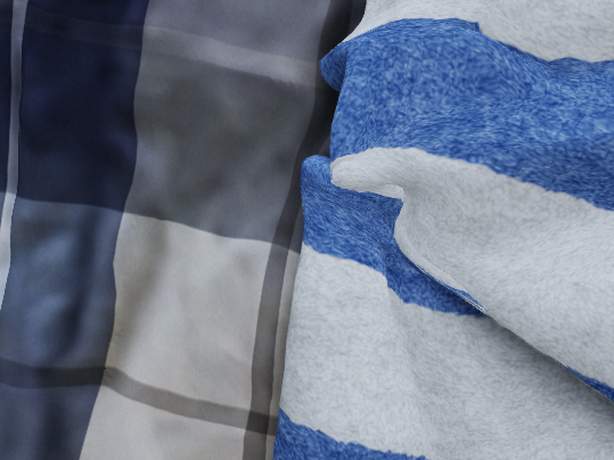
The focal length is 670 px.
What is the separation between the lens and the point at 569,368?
240 millimetres

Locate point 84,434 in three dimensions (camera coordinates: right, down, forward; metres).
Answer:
(-0.094, 0.089, 0.334)

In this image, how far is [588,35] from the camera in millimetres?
223

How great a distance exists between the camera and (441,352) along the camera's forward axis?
10.45 inches

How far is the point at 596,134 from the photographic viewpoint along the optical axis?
0.738 ft

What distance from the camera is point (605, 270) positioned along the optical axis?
23.1 centimetres

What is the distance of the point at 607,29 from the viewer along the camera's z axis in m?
0.220

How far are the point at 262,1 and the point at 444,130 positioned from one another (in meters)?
0.095

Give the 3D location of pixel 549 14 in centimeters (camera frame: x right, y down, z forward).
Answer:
(8.9, -7.9, 22.8)

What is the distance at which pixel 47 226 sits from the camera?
314 millimetres

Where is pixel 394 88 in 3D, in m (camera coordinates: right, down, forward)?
(0.035, -0.055, 0.255)

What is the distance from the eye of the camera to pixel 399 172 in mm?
256

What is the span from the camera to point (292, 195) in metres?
0.291
